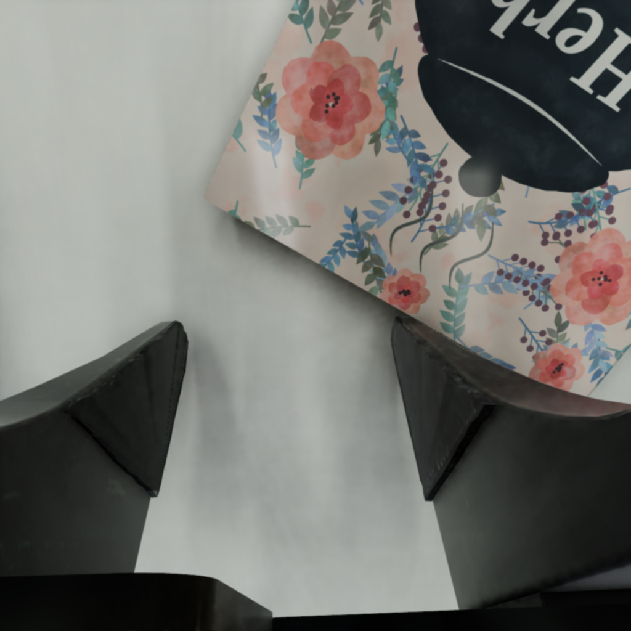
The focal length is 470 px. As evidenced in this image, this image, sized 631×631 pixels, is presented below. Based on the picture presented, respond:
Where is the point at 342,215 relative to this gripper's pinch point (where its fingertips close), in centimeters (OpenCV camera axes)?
(1.7, -2.7, -1.4)

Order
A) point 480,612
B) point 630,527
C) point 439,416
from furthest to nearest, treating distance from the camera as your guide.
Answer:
1. point 439,416
2. point 480,612
3. point 630,527

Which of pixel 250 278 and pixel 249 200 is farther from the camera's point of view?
pixel 250 278

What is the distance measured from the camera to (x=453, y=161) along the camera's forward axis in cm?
12.5

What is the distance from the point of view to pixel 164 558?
202 millimetres

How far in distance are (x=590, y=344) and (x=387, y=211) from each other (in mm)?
72

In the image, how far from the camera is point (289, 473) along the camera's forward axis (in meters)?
0.185

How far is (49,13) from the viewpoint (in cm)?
14.1

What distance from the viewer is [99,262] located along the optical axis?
0.536 ft

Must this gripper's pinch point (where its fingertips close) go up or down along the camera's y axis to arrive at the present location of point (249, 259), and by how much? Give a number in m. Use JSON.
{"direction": "up", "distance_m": 0.019}

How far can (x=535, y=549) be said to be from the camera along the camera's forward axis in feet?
0.227

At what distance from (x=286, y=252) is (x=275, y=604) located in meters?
0.155

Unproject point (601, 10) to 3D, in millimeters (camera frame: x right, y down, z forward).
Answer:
(69, -73, 113)

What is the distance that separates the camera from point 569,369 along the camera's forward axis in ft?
0.460

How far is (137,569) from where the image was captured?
20.4 cm

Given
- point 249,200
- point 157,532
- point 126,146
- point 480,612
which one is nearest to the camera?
point 480,612

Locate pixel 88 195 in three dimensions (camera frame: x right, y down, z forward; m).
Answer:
(-0.076, -0.040, 0.157)

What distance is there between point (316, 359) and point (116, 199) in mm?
87

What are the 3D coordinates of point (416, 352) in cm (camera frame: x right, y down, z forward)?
(2.6, 0.9, 12.0)

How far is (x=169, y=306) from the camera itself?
16.7 centimetres

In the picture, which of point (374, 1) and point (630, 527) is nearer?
point (630, 527)

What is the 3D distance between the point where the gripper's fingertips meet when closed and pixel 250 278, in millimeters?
26

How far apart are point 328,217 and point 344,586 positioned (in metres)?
0.160

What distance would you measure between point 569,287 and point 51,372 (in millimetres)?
180

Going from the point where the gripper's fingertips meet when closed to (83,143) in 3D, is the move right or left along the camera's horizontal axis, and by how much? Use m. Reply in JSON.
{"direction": "left", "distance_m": 0.066}

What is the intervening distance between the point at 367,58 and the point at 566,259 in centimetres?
7.6

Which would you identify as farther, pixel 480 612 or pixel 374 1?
pixel 374 1
